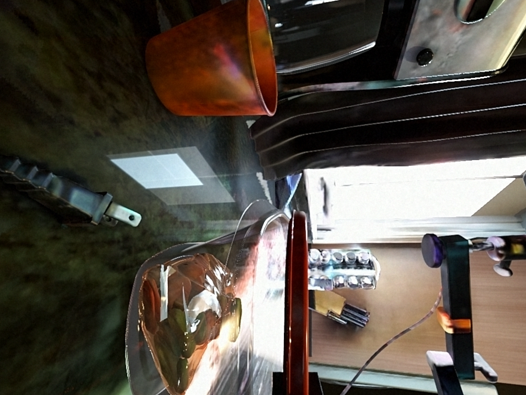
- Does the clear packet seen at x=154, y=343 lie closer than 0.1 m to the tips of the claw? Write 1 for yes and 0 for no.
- 1
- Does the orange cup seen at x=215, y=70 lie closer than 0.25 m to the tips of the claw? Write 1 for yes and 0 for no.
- 1
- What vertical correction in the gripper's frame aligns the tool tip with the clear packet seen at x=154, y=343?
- up by 0.015 m
